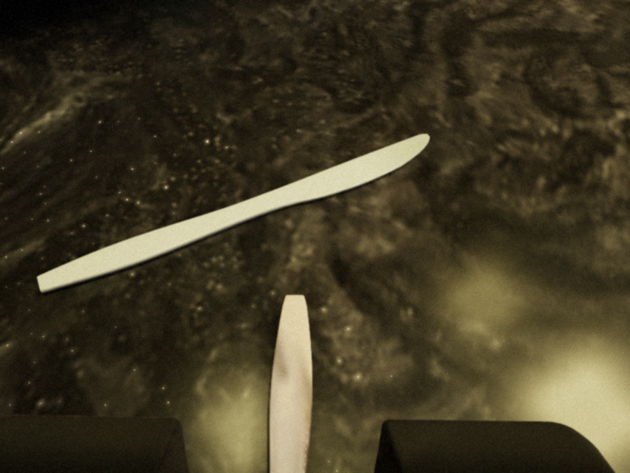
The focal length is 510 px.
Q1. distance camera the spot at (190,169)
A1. Around 24.0 centimetres.

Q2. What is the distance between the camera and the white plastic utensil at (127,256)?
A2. 20.6 centimetres from the camera.

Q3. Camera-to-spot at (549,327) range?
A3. 20.4 centimetres, roughly.

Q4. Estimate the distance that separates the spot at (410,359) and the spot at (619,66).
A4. That's roughly 22.9 centimetres.

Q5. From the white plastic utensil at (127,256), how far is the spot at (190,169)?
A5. Best guess: 5.6 centimetres.

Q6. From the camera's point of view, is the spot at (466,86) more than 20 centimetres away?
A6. Yes.

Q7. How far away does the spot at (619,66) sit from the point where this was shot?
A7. The spot at (619,66) sits about 30.2 centimetres away.

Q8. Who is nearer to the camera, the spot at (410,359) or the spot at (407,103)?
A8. The spot at (410,359) is nearer the lens.

